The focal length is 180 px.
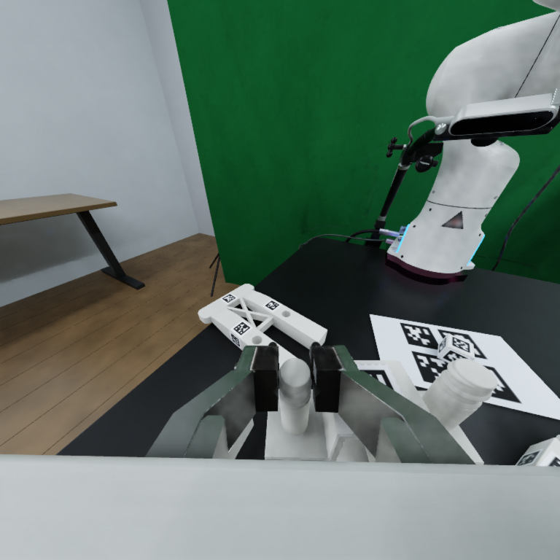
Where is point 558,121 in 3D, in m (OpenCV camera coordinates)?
(0.312, -0.177, 0.196)

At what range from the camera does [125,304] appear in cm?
143.5

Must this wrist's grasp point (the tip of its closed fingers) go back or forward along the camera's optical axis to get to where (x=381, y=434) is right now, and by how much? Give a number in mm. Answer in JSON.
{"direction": "back", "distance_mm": 39}

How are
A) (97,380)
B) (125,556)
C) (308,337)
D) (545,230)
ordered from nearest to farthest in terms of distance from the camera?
(125,556)
(308,337)
(545,230)
(97,380)

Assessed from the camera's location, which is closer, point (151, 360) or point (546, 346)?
point (546, 346)

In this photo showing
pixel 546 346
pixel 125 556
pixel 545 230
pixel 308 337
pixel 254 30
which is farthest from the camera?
pixel 254 30

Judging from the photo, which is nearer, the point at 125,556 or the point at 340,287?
the point at 125,556

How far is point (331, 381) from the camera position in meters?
0.06

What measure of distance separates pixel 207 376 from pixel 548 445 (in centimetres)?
36.5

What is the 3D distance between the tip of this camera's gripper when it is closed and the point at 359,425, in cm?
3.2

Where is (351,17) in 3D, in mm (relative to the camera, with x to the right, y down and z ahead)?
(254, -937, 625)

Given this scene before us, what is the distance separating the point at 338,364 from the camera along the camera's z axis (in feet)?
0.20

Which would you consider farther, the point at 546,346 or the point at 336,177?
the point at 336,177

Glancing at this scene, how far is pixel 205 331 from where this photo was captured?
31.0cm

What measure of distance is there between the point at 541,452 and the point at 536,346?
0.22m

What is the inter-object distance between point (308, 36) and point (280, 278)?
1013 mm

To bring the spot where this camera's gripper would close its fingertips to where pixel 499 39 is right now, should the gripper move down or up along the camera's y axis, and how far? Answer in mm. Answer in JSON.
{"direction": "up", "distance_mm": 392}

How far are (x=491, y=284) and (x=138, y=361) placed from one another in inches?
61.48

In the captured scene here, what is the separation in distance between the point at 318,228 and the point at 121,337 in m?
1.47

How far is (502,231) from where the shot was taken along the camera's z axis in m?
0.72

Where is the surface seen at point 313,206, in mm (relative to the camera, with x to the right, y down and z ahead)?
(193, -427, 1020)

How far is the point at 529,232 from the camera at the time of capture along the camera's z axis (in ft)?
2.27

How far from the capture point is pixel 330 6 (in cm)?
64.0

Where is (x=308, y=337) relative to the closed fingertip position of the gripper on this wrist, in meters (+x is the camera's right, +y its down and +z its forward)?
(0.038, 0.053, 0.189)

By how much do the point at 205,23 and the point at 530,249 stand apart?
5.634 feet

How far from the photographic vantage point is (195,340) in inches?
11.55

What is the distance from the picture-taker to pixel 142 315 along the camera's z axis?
4.384ft
